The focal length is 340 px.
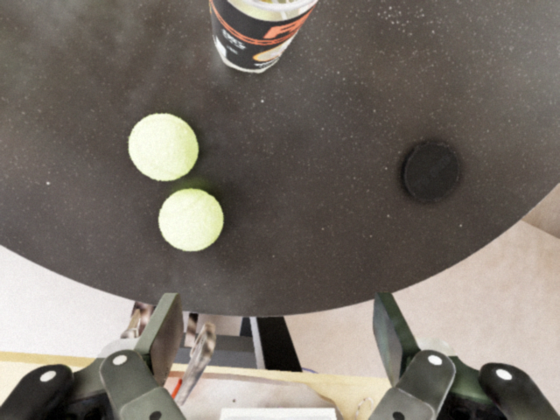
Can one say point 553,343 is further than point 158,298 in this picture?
Yes

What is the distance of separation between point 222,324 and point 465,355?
1.067m

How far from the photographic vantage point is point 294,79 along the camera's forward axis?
1.301 feet

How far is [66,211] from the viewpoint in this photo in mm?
386

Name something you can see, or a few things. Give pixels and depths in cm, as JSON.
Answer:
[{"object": "tennis ball", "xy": [178, 148], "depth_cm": 33.1}, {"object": "black lid", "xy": [430, 175], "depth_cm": 44.1}]

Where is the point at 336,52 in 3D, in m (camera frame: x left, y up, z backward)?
(-0.066, 0.184, -0.398)

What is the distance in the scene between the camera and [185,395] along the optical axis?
17.72 inches

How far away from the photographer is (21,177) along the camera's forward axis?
37.1cm

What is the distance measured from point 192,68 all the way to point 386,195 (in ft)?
0.922

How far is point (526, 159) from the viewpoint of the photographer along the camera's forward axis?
469mm

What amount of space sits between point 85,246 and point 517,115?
1.866 ft

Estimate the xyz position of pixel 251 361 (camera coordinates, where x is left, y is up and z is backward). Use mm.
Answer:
(91, -486, -1095)

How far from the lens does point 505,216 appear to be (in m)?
0.483

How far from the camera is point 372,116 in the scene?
421 millimetres

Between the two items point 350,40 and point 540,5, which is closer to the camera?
point 350,40

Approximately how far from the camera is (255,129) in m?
0.401

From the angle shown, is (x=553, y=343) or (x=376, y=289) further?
(x=553, y=343)

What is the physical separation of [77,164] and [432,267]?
0.469 m
